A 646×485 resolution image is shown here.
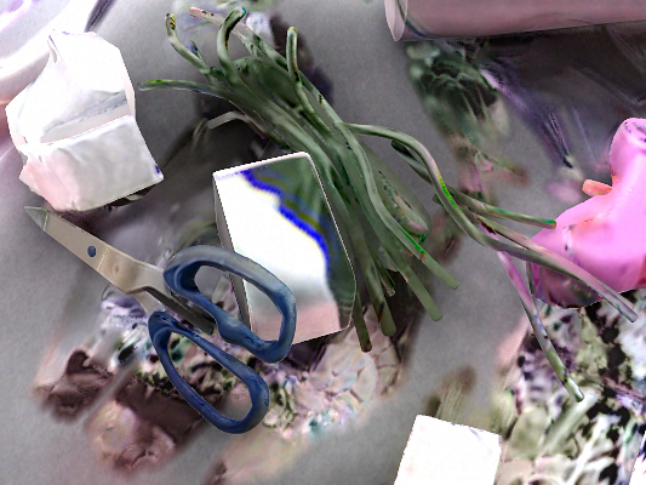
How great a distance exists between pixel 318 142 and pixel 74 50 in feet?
0.46

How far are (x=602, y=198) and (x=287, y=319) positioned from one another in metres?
0.20

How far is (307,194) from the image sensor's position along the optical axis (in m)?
0.38

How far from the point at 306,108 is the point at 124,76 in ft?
0.34

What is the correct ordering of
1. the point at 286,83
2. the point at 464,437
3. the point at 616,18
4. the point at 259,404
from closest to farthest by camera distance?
the point at 464,437, the point at 259,404, the point at 286,83, the point at 616,18

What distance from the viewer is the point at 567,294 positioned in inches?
15.69

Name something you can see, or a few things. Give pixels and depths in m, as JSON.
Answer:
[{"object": "blue scissors", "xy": [139, 275], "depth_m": 0.379}, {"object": "white block", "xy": [79, 173], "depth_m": 0.380}]

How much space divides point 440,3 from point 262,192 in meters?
0.19

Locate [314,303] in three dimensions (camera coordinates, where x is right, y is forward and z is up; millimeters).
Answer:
(-4, 353, -28)

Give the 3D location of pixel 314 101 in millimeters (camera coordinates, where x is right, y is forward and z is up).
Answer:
(-5, 435, 80)

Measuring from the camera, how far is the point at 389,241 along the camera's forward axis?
387 mm

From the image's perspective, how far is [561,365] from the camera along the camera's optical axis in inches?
14.05

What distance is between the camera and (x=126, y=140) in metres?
0.39

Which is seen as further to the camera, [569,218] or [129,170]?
[569,218]

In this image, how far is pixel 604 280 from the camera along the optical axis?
40.0 cm

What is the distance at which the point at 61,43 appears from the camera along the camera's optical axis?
41.3 centimetres

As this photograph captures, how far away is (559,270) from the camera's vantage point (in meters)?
0.40

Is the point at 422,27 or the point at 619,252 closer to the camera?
the point at 619,252
